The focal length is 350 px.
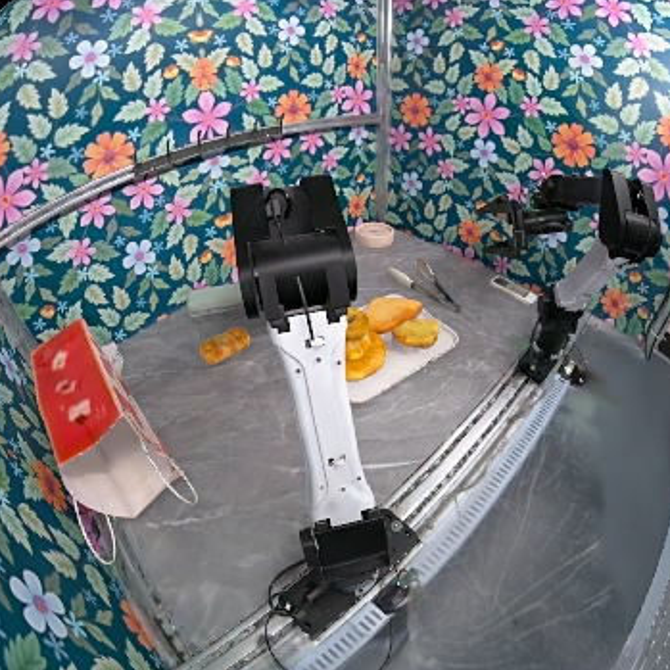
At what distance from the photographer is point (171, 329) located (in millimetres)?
809

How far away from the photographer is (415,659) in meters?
0.285

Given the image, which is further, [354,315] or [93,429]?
[354,315]

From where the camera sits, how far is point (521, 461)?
0.497 m

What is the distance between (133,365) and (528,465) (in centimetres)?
84.1

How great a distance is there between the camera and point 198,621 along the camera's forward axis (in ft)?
1.085

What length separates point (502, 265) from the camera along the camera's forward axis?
3.310 ft

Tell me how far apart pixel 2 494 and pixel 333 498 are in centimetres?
42.8

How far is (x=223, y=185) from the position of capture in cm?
83.3

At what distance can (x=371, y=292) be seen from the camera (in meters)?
0.884

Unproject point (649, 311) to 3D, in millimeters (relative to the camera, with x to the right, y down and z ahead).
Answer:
(833, -96, 662)

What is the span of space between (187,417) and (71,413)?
0.254 meters

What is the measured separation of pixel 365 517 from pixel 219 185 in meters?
0.843

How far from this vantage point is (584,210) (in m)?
0.716

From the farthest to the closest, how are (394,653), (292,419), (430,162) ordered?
(430,162) → (292,419) → (394,653)

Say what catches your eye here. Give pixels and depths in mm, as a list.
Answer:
- yellow fake bread [423,331]: 685 mm
- green case [206,300]: 817 mm

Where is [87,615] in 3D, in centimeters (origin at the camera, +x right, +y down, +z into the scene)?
(-32.3, 33.6, 25.5)
